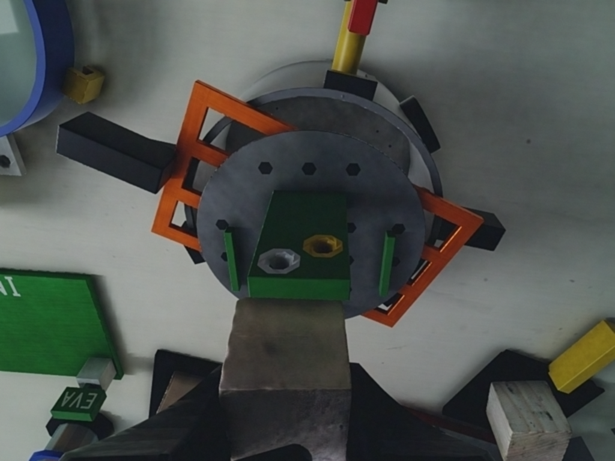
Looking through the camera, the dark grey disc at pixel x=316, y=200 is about 17.0 centimeters away.
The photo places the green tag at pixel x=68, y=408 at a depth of 33.1 centimeters.
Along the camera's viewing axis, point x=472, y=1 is 20.6 centimeters out.
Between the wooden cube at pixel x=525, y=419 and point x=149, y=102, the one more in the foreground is point x=149, y=102.
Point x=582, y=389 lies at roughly 36.2 centimeters from the camera.
